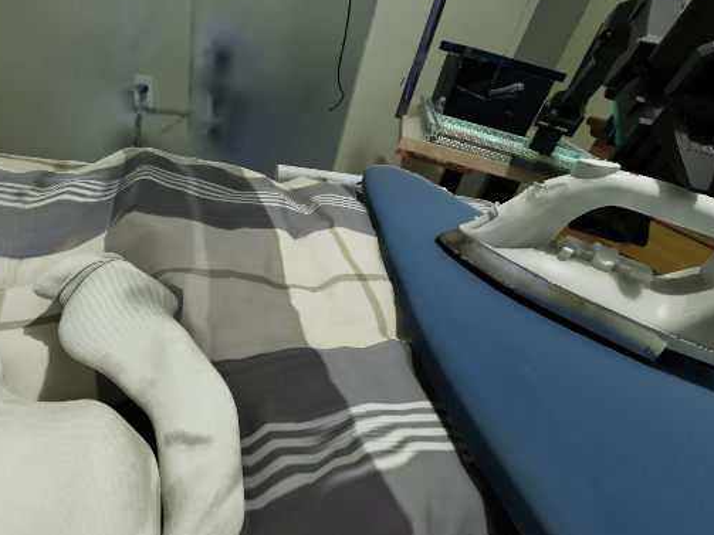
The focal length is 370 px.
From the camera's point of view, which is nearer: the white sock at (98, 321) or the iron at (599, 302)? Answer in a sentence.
Checking the white sock at (98, 321) against the iron at (599, 302), the one with less depth is the white sock.
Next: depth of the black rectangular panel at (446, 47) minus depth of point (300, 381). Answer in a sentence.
The black rectangular panel at (446, 47) is more remote from the camera than point (300, 381) by 89.5 centimetres.
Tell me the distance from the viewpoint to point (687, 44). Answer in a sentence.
Point (687, 44) has a depth from the camera of 36.7 centimetres.
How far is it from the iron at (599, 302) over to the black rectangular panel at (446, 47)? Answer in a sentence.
Going straight from the iron at (599, 302) to the black rectangular panel at (446, 47) covers 105.0 centimetres.
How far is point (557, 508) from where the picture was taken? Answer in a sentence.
Point (557, 508) appears at a camera distance of 18.8 centimetres.
